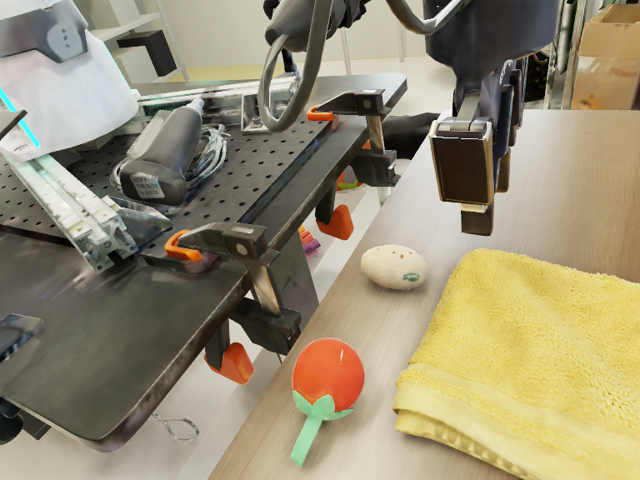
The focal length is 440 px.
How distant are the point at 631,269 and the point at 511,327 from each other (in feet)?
0.462

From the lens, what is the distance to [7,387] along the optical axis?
1.031 ft

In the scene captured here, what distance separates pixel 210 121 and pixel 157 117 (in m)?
0.108

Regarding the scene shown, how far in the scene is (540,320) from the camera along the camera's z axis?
0.310 meters

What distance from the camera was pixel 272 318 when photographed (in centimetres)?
38.4

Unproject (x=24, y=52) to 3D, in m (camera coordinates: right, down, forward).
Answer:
(-0.314, -0.199, 0.467)

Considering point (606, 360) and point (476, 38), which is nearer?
point (476, 38)

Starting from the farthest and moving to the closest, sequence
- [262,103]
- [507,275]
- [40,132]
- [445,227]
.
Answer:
[40,132]
[445,227]
[507,275]
[262,103]

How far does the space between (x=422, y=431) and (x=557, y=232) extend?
250 millimetres

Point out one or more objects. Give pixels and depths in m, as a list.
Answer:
- red plush toy tomato (334, 394): 0.287 m
- plush potato (403, 263): 0.383 m

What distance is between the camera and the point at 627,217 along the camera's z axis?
41.9 centimetres

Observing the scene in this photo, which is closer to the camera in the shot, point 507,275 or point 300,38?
point 300,38

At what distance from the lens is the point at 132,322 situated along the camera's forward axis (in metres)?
0.342

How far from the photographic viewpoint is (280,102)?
568mm

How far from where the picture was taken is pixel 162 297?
1.177ft

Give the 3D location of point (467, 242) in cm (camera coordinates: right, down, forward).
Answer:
(14.6, 0.3, 43.4)

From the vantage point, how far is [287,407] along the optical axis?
33.1 cm

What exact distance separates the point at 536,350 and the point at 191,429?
105.1 cm
